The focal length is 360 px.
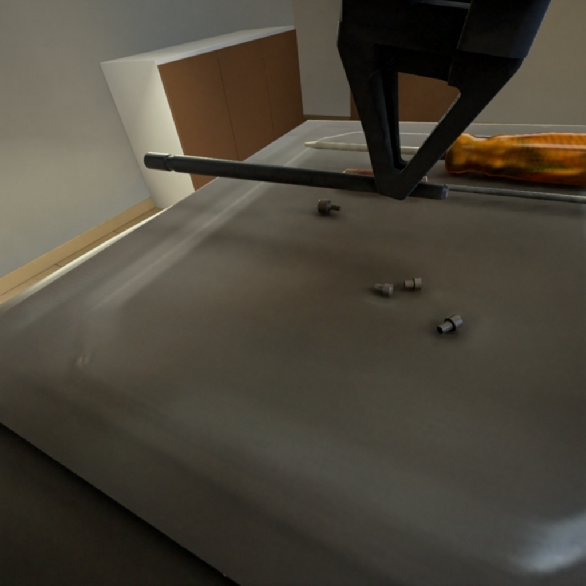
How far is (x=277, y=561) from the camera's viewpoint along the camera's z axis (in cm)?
9.8

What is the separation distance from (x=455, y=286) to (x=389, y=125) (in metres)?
0.086

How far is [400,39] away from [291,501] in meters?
0.160

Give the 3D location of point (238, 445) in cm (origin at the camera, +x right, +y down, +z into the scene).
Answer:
(-1.9, 5.2, 12.4)

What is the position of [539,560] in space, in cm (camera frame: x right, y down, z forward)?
(6.2, 6.7, 9.1)

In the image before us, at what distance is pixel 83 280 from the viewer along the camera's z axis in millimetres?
218

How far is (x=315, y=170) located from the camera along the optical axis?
21.0cm

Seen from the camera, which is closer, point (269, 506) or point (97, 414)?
point (269, 506)

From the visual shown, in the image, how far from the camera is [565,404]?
0.123 m

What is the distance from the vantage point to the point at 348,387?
13.7 cm

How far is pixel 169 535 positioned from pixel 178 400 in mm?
46

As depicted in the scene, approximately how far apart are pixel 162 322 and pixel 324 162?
8.70 inches

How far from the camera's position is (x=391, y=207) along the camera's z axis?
0.810 feet

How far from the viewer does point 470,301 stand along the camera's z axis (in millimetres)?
167

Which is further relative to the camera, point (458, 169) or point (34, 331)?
point (458, 169)

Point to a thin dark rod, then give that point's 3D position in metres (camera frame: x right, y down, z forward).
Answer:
(266, 173), at (-0.016, -0.073, 0.221)

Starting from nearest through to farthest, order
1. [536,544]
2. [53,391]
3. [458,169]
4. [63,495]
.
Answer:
1. [536,544]
2. [63,495]
3. [53,391]
4. [458,169]

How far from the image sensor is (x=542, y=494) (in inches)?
4.03
